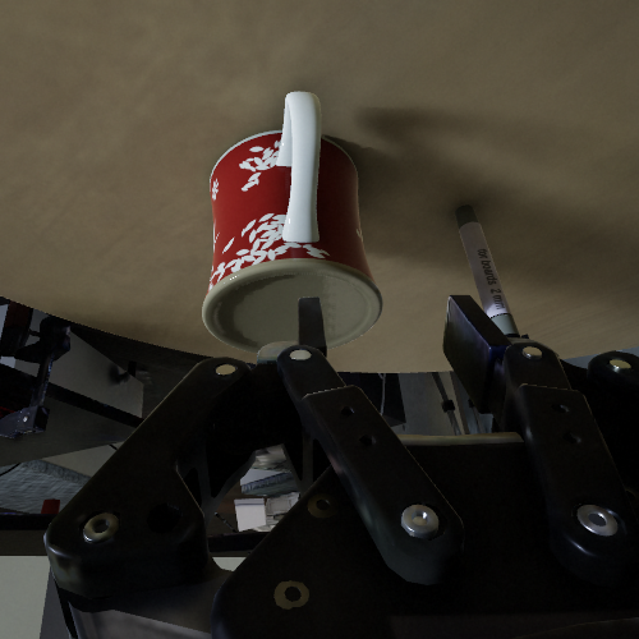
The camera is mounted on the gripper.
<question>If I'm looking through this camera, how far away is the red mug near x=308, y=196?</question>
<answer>Approximately 22.1 centimeters</answer>
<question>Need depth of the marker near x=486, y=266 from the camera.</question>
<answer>Approximately 30.8 centimeters</answer>
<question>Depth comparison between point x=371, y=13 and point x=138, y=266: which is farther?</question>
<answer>Point x=138, y=266</answer>
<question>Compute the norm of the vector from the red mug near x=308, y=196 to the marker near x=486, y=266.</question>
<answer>Approximately 14.0 centimeters</answer>
